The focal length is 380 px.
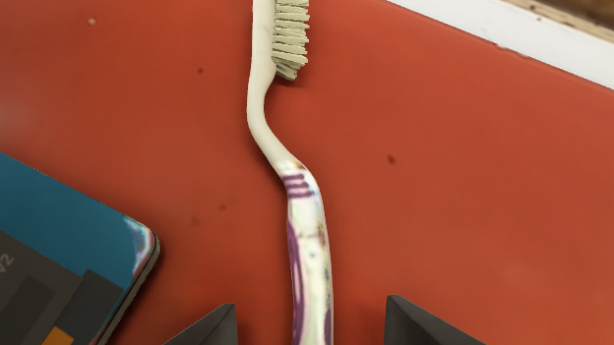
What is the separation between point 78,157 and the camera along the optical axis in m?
0.116

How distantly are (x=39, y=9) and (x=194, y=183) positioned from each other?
0.087 m

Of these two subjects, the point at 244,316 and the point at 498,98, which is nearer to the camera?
the point at 244,316

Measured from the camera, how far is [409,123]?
12.1 centimetres

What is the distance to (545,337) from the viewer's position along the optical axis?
10.1cm

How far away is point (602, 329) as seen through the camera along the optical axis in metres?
0.102

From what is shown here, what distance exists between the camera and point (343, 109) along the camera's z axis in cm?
12.2

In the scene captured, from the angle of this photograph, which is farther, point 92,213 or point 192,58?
point 192,58

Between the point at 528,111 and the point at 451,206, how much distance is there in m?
0.043

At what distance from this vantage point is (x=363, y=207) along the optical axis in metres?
0.112

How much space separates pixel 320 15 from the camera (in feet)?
0.440

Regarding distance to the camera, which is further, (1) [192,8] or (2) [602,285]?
(1) [192,8]

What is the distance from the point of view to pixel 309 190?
10.1cm

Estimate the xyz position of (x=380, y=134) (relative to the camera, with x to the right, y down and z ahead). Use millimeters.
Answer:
(23, -12, 120)

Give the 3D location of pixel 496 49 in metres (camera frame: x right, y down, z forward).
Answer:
(0.065, -0.042, 0.130)

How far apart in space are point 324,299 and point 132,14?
0.380ft

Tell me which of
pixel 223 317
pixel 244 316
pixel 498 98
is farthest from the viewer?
pixel 498 98

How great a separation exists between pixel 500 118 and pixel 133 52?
4.83 inches

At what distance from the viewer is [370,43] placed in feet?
0.428

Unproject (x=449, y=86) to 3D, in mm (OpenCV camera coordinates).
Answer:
(47, -28, 125)

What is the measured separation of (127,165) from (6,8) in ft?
0.254

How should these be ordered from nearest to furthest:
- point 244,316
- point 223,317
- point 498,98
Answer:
point 223,317 → point 244,316 → point 498,98

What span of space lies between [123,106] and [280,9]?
0.193 feet
